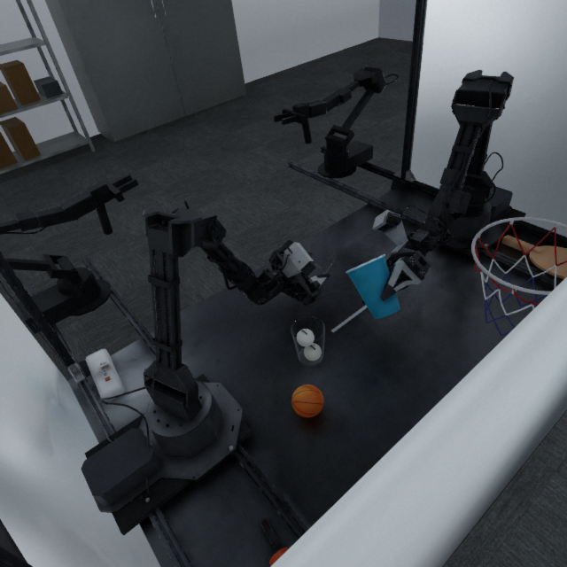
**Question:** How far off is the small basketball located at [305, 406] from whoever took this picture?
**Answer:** 799 mm

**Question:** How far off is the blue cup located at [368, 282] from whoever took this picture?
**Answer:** 844 mm

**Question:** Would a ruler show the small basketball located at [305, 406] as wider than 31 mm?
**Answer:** Yes

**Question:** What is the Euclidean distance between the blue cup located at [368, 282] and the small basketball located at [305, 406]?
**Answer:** 276 mm

